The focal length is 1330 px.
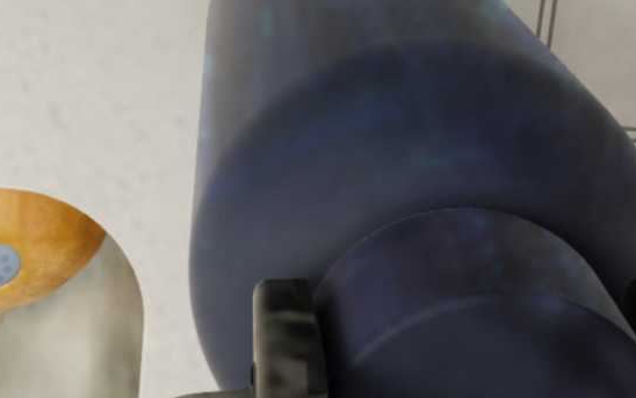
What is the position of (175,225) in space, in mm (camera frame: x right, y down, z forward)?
(-46, 9, 424)

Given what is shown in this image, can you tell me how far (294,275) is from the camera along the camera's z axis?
0.576ft

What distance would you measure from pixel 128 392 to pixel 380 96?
17.45 inches

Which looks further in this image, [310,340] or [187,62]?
[187,62]

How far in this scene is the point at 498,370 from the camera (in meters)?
0.148

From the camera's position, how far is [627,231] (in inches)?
7.08

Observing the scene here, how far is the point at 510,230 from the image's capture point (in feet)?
0.539

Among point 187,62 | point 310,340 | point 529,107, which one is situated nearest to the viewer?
point 310,340

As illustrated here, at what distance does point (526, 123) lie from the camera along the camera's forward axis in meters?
0.178

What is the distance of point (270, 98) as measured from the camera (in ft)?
0.637

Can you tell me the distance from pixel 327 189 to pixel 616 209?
0.126 ft

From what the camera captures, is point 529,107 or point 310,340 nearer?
point 310,340

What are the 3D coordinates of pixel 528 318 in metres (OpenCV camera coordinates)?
(0.023, 0.013, 0.146)

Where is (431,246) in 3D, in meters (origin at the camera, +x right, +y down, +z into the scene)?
(0.013, 0.006, 0.160)

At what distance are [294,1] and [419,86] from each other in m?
0.066

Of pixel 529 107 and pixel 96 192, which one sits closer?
pixel 529 107

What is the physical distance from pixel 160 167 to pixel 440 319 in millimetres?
280

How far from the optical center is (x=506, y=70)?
0.185 meters

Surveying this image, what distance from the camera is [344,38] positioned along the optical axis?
201 mm

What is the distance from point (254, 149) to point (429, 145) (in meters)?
0.026

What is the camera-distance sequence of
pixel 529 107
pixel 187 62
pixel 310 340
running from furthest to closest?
pixel 187 62 > pixel 529 107 > pixel 310 340

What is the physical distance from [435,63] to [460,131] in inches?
0.54

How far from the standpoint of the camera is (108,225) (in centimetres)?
42.3
